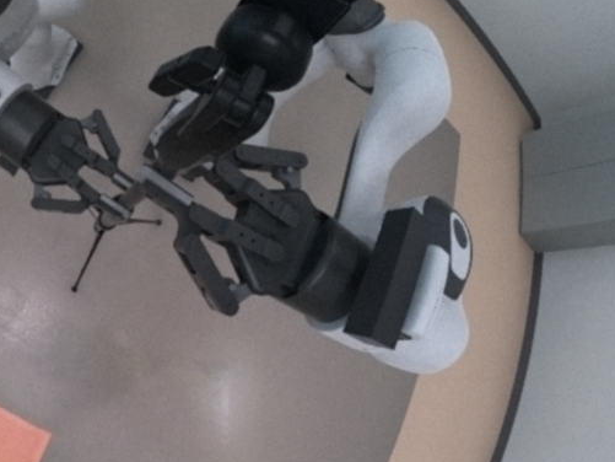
From where the picture was taken, the surface at (x=187, y=86) is about 11.3 centimetres away.
Seen from the camera, the surface at (x=225, y=281) lies at a depth of 22.2 centimetres.
The distance from the camera to the surface at (x=399, y=353) is 30.1 centimetres.
The camera's distance to the black phone stand at (x=217, y=117) comes out to 12.1 centimetres.
The surface at (x=224, y=349) lies at roughly 104.9 centimetres from the camera.
Along the camera's viewing axis, the surface at (x=266, y=377) is 113.0 centimetres out.
